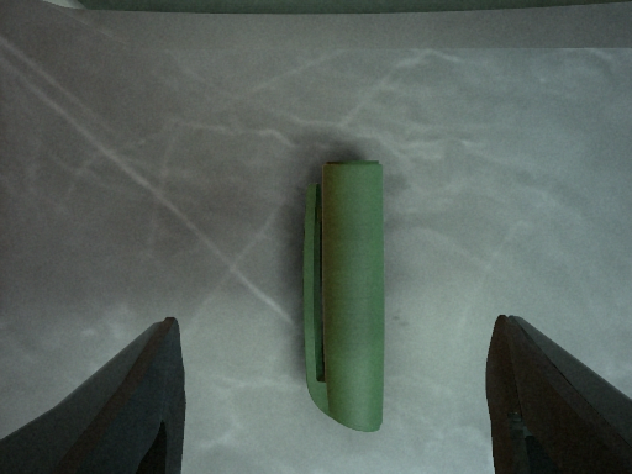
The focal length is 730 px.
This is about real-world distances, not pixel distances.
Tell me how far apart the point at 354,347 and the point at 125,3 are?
0.444 ft

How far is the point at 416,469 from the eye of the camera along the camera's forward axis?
173 millimetres

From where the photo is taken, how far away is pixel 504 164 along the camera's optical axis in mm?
166

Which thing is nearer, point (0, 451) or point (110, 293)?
point (0, 451)

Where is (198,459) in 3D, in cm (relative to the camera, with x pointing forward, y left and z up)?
(17.3, 2.8, -5.3)

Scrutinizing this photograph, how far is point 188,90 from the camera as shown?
164mm

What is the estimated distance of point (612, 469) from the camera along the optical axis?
0.069 metres

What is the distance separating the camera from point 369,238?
0.504 ft

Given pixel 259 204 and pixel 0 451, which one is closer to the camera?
pixel 0 451

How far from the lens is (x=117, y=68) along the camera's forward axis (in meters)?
0.163

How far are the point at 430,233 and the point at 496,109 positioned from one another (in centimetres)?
3.2

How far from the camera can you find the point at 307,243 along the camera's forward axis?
0.160m

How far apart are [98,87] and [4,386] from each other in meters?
0.073

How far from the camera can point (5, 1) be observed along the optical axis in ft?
0.531

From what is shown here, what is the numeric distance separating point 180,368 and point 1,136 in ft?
0.270

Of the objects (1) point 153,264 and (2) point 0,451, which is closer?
(2) point 0,451

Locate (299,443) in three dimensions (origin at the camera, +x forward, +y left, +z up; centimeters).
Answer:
(17.3, 0.4, -4.9)
